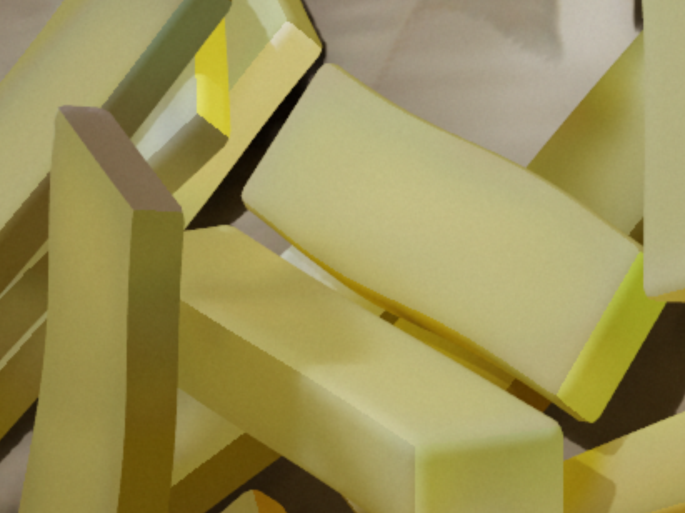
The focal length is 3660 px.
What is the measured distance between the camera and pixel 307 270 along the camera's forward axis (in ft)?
1.833

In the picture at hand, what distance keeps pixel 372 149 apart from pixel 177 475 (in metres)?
0.060

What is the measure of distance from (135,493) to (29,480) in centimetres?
3.1

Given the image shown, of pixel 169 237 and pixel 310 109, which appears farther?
pixel 310 109

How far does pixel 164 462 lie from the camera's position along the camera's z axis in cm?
53.4

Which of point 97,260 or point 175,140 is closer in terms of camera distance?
point 97,260

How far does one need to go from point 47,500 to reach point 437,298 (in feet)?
0.245

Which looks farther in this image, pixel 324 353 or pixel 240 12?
pixel 240 12

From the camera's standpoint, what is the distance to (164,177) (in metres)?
0.589

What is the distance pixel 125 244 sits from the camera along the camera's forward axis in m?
0.523

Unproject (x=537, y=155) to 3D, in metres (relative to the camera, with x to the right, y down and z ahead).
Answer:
(0.028, -0.015, 0.532)

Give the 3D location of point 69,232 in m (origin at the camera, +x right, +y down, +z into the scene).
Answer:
(-0.040, -0.004, 0.541)

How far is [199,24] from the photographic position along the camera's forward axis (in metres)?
0.585

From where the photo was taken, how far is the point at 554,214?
0.508 m

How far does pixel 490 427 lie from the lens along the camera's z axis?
0.485 m

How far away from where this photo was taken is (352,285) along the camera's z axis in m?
0.536

